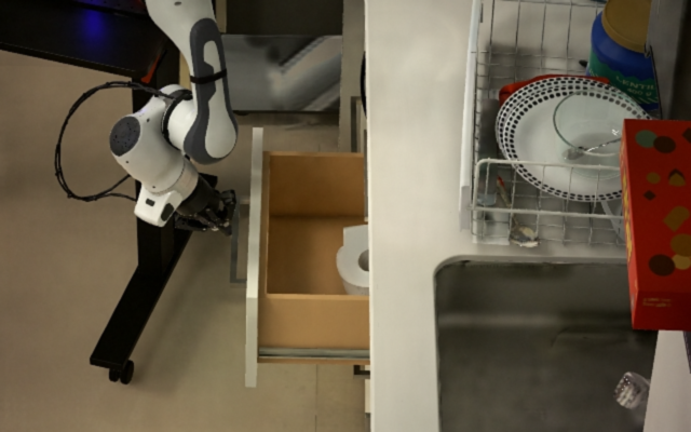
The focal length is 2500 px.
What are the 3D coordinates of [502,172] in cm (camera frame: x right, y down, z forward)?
(26.4, -7.3, 419.5)

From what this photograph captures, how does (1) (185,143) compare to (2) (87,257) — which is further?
(2) (87,257)

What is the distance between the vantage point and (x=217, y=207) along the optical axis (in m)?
4.430

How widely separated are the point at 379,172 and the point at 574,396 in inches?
20.21

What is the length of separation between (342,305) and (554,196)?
42.3 centimetres

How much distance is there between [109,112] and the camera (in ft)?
18.507

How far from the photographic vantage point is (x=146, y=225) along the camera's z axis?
5022mm

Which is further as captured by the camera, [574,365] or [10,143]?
[10,143]

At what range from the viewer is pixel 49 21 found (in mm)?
4483

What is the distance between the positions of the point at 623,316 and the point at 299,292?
2.200ft

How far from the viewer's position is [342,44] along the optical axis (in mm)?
5320

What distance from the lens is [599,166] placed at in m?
3.919

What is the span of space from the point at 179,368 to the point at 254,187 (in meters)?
0.705

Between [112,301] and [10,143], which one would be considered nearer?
[112,301]

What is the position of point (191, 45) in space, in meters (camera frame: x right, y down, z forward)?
(-0.256, -0.283, 4.155)

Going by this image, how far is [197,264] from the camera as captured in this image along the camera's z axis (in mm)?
5272

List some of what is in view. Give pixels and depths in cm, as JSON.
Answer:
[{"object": "white dish rack", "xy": [617, 206], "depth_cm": 412.0}]

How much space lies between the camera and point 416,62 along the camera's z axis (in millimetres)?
4414
